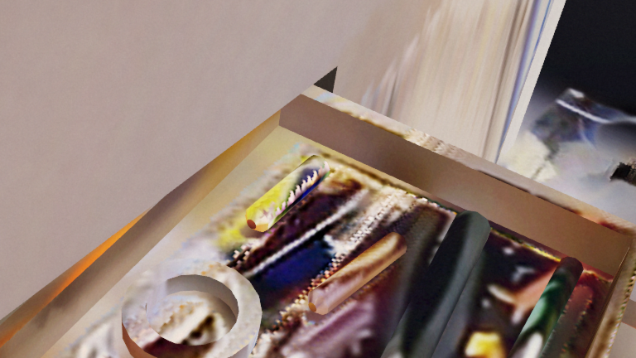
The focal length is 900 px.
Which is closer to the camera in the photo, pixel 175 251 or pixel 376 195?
pixel 175 251

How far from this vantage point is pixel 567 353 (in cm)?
45.6

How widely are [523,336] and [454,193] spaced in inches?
4.37

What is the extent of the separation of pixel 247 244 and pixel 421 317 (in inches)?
4.20

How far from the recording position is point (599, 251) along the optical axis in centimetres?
49.9

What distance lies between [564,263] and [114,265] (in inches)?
9.34

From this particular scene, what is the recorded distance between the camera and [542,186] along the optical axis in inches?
19.95

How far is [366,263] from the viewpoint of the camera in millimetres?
466

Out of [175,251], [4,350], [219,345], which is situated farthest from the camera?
[175,251]

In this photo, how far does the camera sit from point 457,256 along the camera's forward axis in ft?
1.53

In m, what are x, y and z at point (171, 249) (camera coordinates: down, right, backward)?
(0.037, -0.076, -0.473)

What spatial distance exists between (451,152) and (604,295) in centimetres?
11.7

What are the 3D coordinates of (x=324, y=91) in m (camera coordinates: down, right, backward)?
(-0.053, 0.004, -0.546)

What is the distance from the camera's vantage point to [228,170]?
52.2 centimetres

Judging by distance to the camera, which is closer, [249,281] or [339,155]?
[249,281]

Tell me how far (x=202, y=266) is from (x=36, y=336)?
87 mm

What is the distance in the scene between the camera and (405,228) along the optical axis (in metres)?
0.51

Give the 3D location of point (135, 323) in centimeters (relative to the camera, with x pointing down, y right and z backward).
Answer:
(6.7, -8.4, -41.8)

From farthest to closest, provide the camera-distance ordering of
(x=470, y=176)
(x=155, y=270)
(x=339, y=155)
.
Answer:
(x=339, y=155) > (x=470, y=176) > (x=155, y=270)

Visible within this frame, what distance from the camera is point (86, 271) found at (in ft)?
1.37

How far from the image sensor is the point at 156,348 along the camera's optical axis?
40.9cm

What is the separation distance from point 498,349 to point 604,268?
0.10 m

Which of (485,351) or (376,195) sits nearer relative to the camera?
(485,351)
